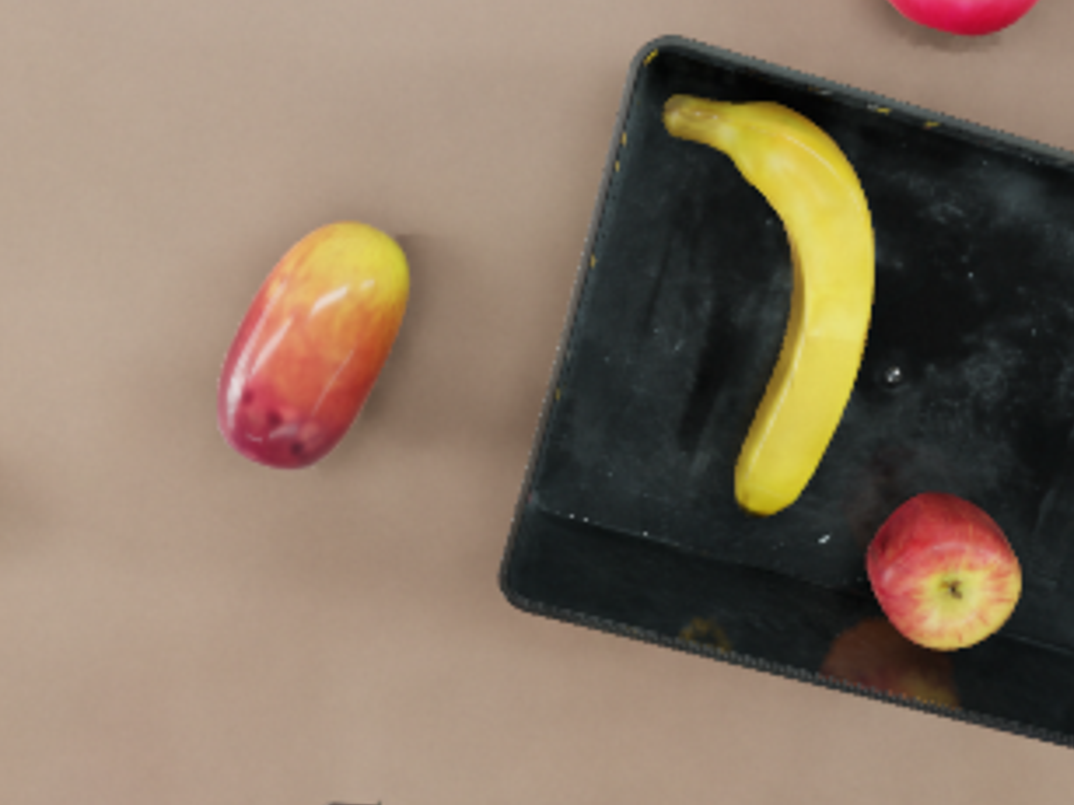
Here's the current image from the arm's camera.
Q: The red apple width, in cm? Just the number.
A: 6.5
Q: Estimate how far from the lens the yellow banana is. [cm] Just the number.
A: 59.5
